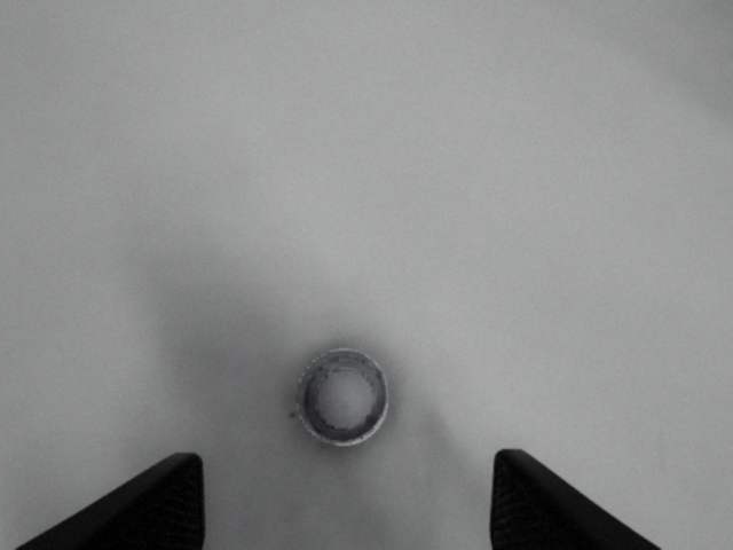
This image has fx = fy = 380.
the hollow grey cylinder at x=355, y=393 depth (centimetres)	14
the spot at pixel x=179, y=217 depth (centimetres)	18
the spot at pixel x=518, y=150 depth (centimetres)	19
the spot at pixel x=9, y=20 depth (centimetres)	25
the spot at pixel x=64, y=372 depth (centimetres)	14
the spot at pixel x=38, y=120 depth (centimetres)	21
